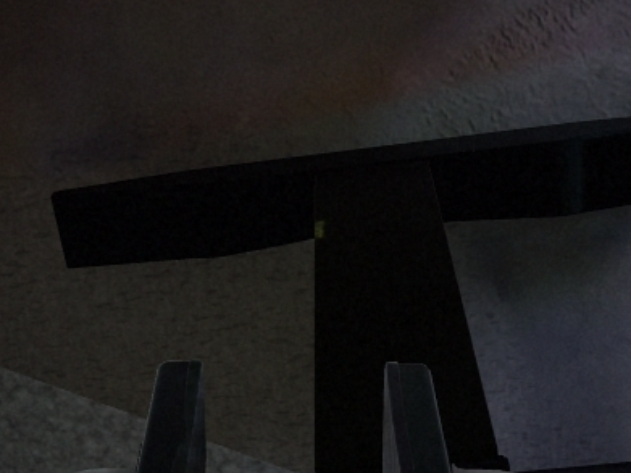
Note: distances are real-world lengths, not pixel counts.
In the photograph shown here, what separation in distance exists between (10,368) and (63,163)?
25.0 cm

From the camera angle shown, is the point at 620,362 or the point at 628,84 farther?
the point at 620,362

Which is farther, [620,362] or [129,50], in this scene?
[620,362]

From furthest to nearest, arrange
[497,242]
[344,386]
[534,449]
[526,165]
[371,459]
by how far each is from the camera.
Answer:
[534,449] → [497,242] → [526,165] → [344,386] → [371,459]

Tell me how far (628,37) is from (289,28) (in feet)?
1.068

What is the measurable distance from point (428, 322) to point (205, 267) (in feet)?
1.661

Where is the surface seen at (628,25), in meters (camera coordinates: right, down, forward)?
(0.299, -0.202, 1.190)

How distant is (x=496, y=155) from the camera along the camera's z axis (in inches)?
43.37

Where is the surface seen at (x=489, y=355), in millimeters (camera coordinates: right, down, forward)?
(187, 128, 1333)

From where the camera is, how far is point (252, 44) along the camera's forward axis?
3.934 ft

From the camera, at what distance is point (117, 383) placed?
1.351 metres

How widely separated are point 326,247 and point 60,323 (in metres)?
0.468

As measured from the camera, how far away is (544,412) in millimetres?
1361

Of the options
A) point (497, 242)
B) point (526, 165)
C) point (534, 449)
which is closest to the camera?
point (526, 165)

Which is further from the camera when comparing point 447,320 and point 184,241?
point 184,241

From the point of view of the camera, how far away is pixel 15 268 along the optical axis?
129.7 centimetres

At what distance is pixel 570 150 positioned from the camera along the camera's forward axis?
3.616 ft

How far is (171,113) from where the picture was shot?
48.34 inches

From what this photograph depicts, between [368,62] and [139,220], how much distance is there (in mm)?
273

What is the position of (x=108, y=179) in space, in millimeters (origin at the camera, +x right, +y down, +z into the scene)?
(-210, -58, 1256)

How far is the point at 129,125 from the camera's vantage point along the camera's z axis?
123.3 cm

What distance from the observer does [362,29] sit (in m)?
1.193

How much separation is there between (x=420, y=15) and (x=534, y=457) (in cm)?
51.8
